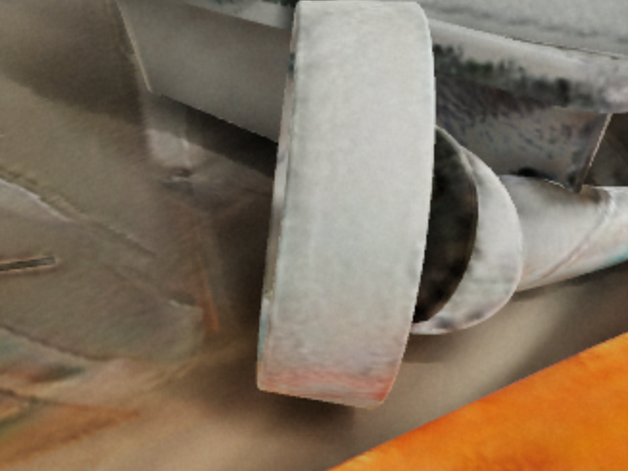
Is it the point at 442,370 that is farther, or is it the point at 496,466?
the point at 442,370

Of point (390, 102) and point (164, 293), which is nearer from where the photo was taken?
point (390, 102)

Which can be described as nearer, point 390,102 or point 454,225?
point 390,102

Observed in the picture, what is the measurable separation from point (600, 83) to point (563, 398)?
0.239ft

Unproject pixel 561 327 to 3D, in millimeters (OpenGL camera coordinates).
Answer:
(67, -25, -222)

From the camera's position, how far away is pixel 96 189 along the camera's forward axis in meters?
0.291

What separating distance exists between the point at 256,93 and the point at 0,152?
0.100 metres

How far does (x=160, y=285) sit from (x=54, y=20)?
252 mm

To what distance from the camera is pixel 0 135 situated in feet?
1.074

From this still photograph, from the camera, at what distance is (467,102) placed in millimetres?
230

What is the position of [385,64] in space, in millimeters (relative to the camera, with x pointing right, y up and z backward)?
(13, 32, -154)

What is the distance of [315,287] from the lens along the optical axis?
15.1 cm

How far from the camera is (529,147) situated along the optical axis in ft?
0.735

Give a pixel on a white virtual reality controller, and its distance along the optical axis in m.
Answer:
(375, 250), 0.148 m

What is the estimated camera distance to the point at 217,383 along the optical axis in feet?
0.686

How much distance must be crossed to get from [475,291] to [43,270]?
132 mm

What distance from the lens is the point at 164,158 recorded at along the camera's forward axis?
308mm

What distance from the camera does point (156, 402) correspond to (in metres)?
0.204
